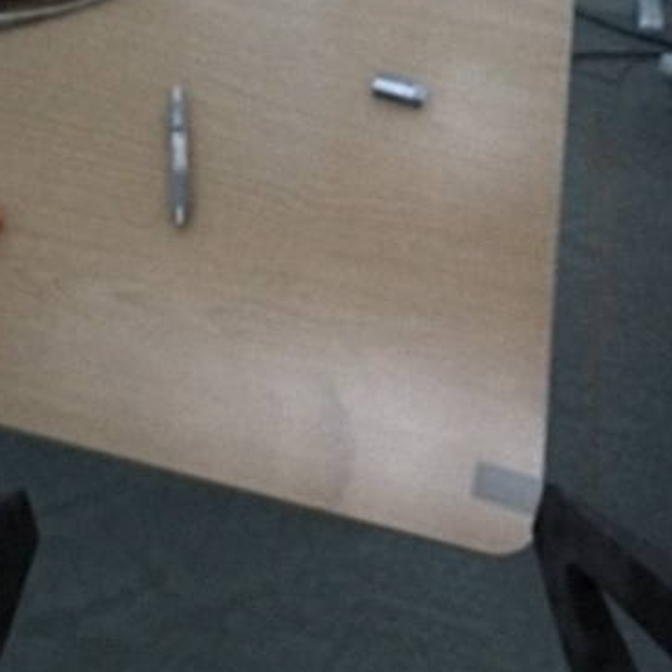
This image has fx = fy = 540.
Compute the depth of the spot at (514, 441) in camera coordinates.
33 cm
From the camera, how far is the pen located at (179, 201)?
39 cm
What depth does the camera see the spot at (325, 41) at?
50 cm
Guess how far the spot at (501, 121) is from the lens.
46 cm
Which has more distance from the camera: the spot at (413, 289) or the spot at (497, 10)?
The spot at (497, 10)
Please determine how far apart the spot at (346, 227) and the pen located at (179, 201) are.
12 cm
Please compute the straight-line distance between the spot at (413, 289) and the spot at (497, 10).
36 cm
